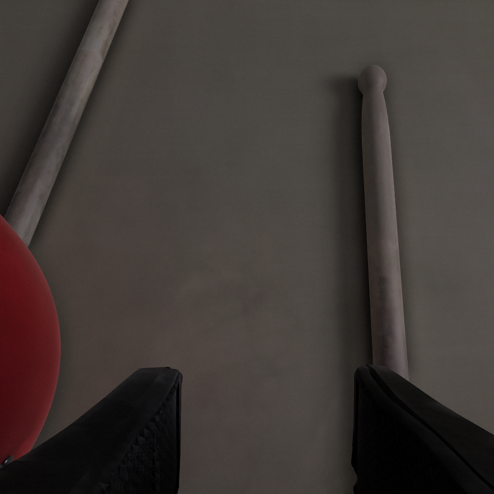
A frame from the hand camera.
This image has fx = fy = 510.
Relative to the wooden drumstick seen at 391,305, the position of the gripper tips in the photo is lower.
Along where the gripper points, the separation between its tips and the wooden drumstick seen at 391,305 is 126 mm.
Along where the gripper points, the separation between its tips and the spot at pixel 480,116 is 210 mm.
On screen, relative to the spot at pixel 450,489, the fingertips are higher.
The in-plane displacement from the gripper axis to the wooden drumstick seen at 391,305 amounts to 60 mm to the right and 21 mm down.
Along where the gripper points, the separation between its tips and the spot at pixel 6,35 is 218 mm.
